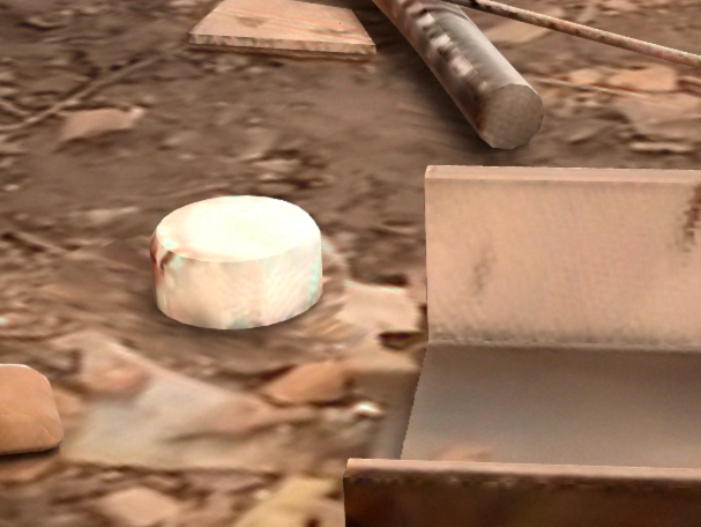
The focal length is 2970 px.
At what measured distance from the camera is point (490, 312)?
57.4 cm

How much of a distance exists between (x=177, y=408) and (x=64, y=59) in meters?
0.189

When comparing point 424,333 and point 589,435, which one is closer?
point 589,435

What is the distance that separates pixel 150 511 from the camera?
0.536 m

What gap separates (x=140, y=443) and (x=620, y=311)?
0.313ft

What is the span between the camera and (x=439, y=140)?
683 mm

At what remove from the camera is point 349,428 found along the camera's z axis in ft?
1.842

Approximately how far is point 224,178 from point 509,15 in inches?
3.38

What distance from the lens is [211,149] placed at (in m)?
0.684

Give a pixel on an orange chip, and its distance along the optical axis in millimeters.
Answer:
(15, 424), 554 millimeters

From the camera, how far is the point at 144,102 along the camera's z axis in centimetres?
71.1

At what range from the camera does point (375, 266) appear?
0.624m

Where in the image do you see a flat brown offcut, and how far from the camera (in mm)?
(320, 31), 740 mm

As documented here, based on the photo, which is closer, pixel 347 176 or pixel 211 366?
pixel 211 366

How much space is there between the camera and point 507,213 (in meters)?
0.566

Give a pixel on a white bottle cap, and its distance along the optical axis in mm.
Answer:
(228, 237), 605 mm

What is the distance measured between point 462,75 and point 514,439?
160 millimetres

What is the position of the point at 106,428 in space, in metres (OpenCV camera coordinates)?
(-0.046, 0.031, 0.565)

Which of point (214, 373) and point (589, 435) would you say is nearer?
point (589, 435)

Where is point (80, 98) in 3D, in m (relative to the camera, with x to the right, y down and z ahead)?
(-0.065, -0.040, 0.715)
